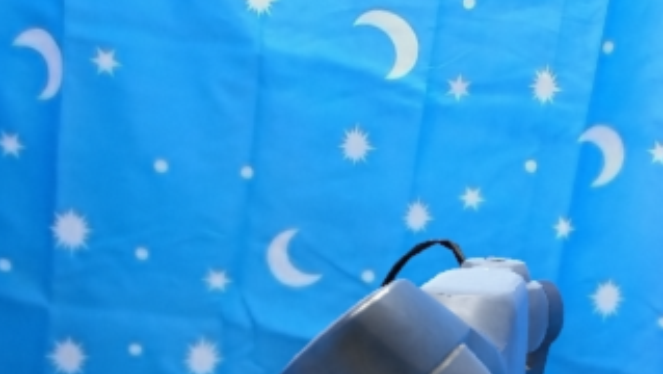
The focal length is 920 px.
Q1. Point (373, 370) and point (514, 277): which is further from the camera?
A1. point (514, 277)

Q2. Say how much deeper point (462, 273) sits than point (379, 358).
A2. 26.9cm

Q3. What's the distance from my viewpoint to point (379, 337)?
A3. 41.3cm

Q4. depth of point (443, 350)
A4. 42.0cm

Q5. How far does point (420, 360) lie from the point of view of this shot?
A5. 41.1cm

